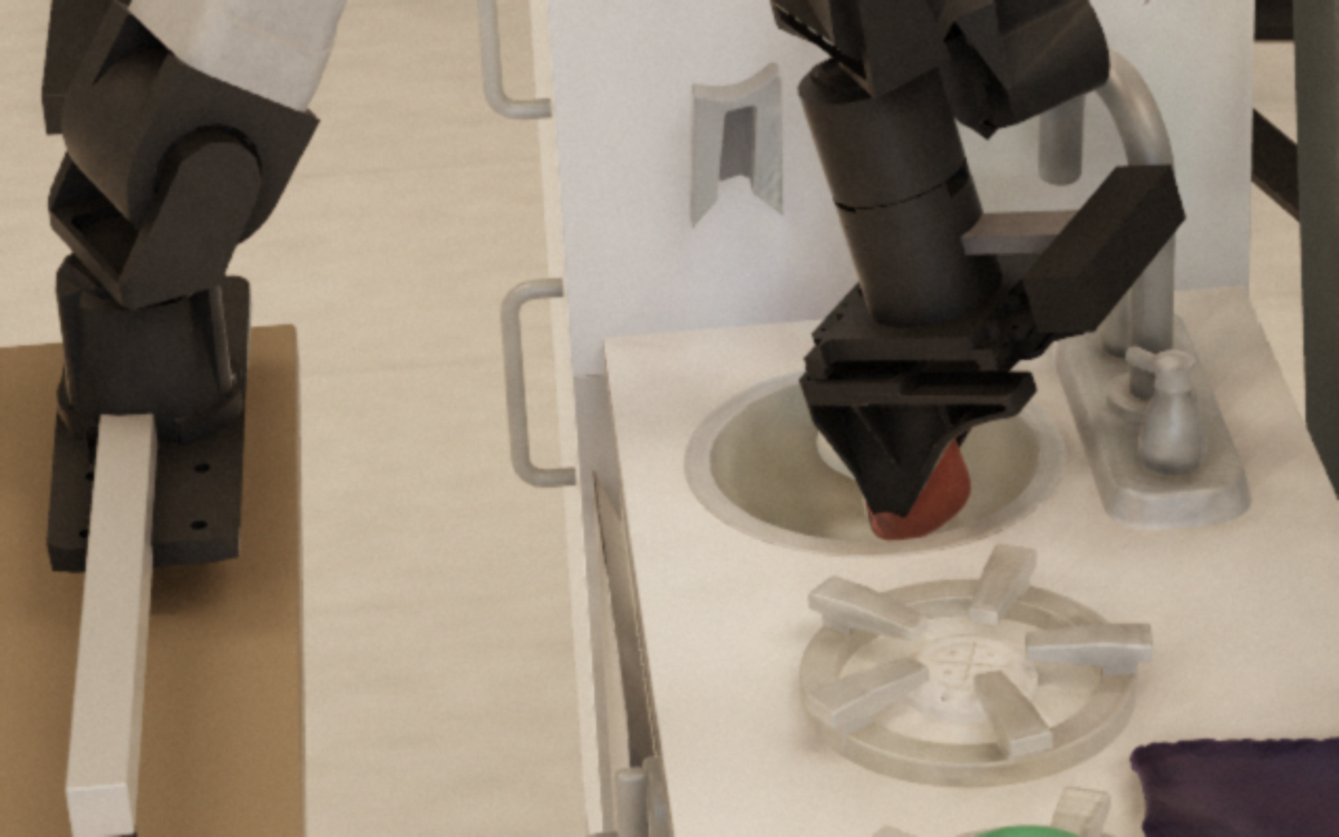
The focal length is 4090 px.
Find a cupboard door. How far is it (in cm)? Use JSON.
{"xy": [630, 710], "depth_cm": 171.3}
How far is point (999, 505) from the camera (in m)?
1.77
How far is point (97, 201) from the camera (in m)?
1.53
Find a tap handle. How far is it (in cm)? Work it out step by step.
Pixel: (1174, 440)
Opposite edges: (1159, 351), (1176, 474)
Apparent size = √((1176 − 1159)² + (474 − 351)²) = 124 px
Actual size ≈ 5.2 cm
Distance = focal length × actual size / apparent size = 4090 × 5.2 / 124 = 171.5 cm
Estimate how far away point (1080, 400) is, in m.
1.76
